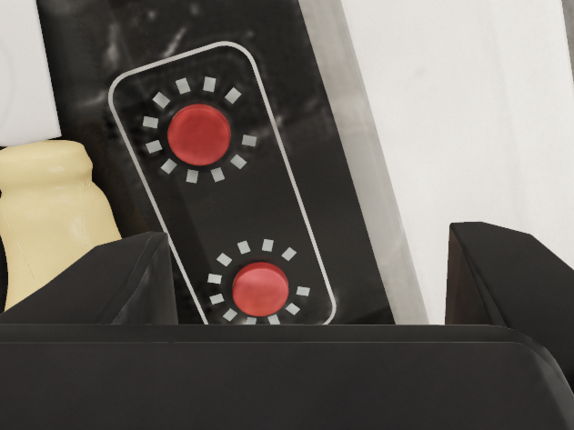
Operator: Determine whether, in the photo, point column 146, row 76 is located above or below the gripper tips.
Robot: above
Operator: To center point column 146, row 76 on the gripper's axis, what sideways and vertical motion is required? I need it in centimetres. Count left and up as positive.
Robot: +3.3, +2.9
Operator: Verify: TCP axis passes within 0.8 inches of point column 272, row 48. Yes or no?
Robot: no
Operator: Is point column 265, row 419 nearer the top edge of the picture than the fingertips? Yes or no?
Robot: no
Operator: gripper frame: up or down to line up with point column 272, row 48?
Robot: up
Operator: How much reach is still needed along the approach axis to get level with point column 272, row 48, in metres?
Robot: 0.035
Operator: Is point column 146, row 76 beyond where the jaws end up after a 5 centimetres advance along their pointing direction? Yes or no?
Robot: no
